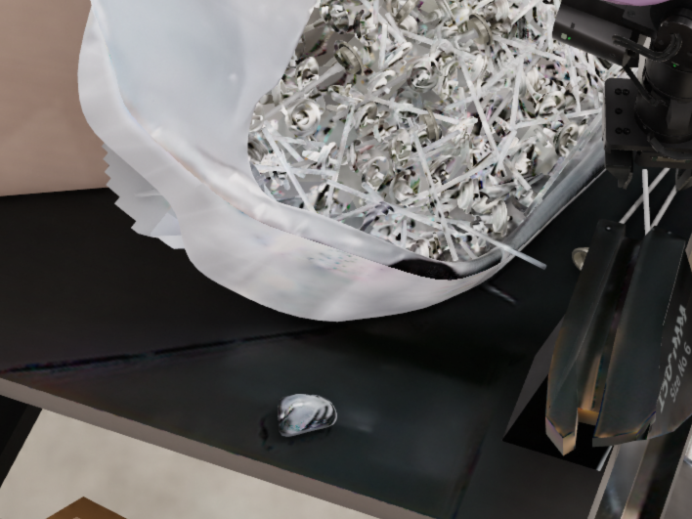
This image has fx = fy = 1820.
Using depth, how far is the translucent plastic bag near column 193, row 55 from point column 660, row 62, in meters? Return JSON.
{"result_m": 0.35}
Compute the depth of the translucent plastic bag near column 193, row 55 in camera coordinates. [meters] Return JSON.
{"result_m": 1.37}
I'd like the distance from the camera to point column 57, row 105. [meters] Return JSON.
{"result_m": 1.54}
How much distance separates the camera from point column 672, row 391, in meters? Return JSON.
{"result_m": 1.35}
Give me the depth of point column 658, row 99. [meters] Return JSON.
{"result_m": 1.39}
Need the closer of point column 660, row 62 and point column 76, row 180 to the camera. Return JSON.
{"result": "point column 660, row 62"}
